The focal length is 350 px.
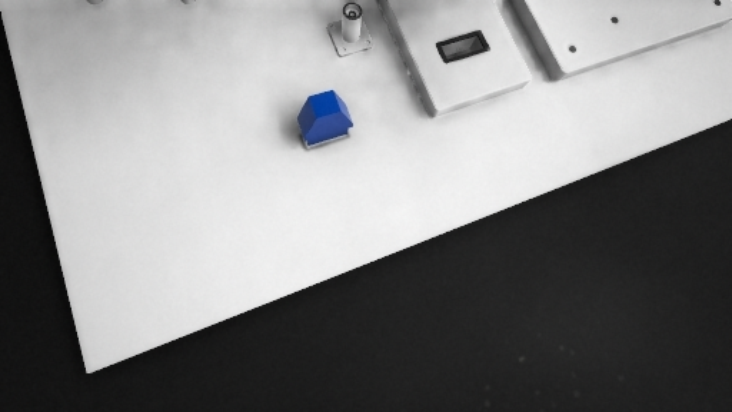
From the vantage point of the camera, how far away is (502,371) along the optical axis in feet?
0.478

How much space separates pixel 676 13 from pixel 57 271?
0.306 meters

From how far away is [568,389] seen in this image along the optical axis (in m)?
0.147

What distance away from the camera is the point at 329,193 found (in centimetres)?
14.8

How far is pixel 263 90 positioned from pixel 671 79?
202 millimetres

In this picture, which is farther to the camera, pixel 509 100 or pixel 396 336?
pixel 509 100

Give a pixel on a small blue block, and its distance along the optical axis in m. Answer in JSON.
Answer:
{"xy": [322, 120], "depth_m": 0.130}

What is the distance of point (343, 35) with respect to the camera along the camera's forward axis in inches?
6.27

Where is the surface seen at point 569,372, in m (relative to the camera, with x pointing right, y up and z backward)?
(0.086, -0.071, -0.148)

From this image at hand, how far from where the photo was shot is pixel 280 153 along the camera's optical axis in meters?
0.149

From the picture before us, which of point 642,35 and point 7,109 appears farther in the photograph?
point 642,35

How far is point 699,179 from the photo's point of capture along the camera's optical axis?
0.572ft

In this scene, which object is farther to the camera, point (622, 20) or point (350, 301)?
point (622, 20)

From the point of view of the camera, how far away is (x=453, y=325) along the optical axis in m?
0.148

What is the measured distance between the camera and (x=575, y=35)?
0.168 meters

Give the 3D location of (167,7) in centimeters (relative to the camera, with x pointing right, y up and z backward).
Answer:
(-9.0, 9.0, -15.9)

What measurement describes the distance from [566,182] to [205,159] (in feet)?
0.523

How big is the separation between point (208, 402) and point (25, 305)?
0.079 metres
